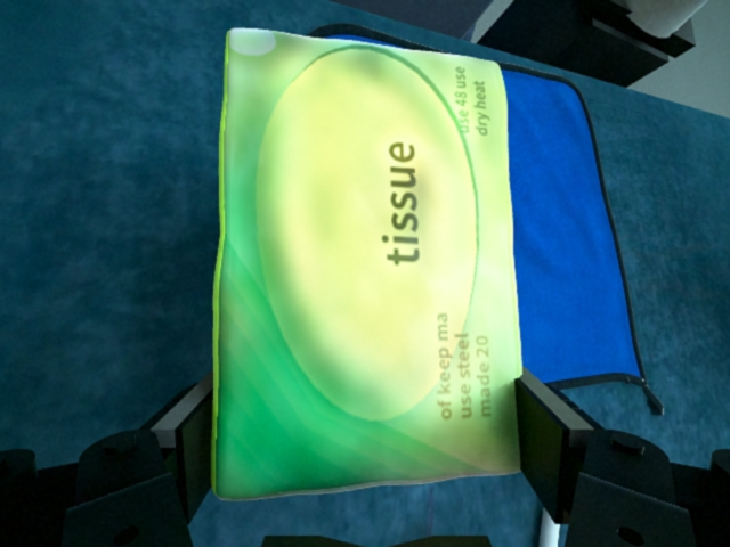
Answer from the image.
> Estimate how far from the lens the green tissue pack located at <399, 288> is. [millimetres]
96
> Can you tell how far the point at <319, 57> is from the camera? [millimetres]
110
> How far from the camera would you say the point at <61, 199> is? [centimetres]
18.3
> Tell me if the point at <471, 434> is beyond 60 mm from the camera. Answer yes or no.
Yes.
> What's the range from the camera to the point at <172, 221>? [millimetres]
201
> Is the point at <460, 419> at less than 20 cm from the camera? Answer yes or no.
Yes.
